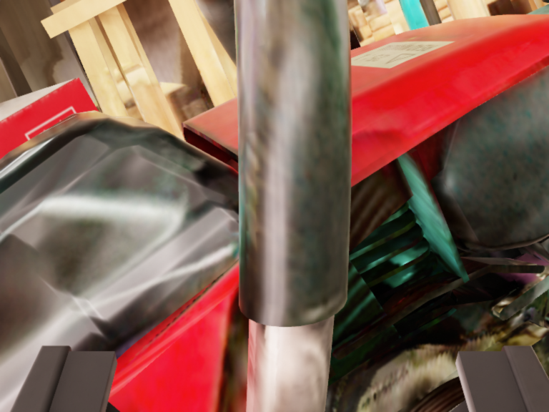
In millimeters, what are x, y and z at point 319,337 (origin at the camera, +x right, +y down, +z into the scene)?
(10, 29, 144)

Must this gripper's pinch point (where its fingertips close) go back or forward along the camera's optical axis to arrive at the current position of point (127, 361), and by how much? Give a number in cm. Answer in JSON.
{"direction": "forward", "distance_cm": 5.4}

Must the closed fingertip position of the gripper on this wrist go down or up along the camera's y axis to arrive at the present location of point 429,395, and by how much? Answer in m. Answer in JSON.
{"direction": "down", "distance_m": 0.030}

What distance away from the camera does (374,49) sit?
25.0 cm

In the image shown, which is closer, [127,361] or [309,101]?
[309,101]

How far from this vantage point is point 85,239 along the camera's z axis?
169 millimetres

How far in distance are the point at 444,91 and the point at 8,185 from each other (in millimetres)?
125

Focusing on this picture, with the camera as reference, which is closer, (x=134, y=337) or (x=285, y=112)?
(x=285, y=112)

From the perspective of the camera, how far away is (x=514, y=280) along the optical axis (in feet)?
0.762

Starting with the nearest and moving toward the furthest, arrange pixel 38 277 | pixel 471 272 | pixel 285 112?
1. pixel 285 112
2. pixel 38 277
3. pixel 471 272

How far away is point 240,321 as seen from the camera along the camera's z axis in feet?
0.561

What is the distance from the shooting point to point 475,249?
0.220m

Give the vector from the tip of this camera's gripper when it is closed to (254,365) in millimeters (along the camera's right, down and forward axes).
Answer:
(-6, 7, 33)

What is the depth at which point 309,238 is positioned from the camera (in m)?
0.128

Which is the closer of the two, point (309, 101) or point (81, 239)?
point (309, 101)

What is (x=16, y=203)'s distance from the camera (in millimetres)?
172

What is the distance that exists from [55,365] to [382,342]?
5.09 inches

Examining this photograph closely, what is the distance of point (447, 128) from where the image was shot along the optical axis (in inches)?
8.30

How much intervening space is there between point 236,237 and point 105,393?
8.1 centimetres

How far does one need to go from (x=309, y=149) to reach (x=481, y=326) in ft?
0.435

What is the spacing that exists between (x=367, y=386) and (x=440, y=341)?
1.19 inches

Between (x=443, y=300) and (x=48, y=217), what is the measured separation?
129 millimetres

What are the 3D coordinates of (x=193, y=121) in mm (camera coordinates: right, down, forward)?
(-32, -33, 256)

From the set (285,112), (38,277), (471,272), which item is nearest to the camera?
(285,112)

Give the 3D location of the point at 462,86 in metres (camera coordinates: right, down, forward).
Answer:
(0.054, -0.035, 0.187)

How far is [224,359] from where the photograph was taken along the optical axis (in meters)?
0.171

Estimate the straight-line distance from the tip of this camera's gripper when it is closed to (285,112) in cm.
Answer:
4.8
